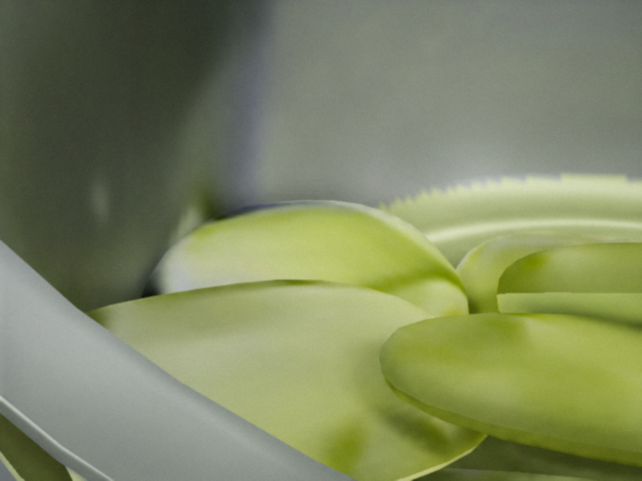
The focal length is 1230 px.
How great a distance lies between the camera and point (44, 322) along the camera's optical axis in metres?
0.132

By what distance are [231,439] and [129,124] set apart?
0.213 m

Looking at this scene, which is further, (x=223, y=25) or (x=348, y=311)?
(x=223, y=25)

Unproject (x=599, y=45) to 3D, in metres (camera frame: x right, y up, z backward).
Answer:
(0.094, 0.065, -0.414)

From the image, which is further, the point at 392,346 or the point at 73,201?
the point at 73,201

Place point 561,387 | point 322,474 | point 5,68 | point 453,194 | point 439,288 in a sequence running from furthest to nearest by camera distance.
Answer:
point 453,194
point 439,288
point 5,68
point 561,387
point 322,474

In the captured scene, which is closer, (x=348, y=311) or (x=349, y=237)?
(x=348, y=311)

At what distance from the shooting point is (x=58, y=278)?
272 millimetres

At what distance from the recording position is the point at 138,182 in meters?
0.323

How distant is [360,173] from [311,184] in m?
0.020

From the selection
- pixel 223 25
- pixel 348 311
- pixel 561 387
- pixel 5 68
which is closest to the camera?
pixel 561 387

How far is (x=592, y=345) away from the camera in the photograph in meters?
0.256

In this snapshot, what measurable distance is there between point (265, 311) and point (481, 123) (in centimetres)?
16.2

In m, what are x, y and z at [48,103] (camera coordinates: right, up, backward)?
(-0.063, 0.032, -0.285)

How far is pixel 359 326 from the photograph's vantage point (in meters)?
0.285

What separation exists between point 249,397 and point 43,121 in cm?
8.5

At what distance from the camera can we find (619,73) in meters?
0.416

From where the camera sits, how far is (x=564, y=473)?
0.318 meters

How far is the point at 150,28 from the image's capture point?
0.329 meters

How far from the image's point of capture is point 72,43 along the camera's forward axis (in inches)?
11.72

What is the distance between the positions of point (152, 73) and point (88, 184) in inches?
1.79

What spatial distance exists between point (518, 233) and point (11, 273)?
25.2 centimetres

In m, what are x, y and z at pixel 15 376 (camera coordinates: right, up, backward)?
(-0.031, -0.014, -0.124)
